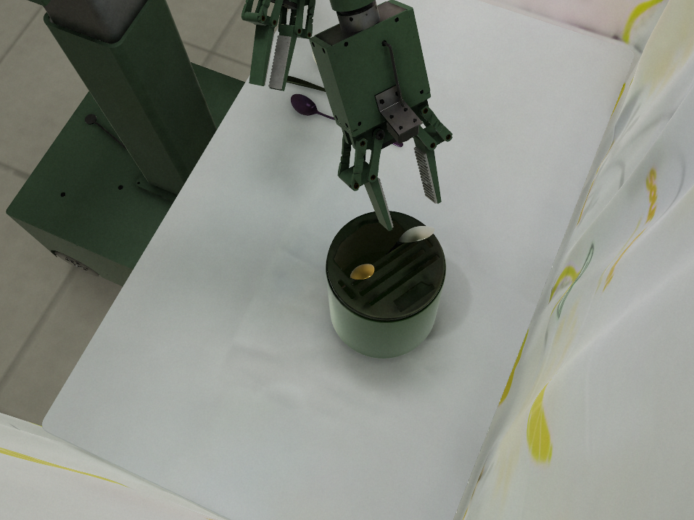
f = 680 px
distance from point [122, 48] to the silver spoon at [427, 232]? 61.2cm
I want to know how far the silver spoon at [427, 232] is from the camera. 77.7cm
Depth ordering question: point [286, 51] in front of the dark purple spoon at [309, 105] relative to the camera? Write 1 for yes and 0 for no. 1
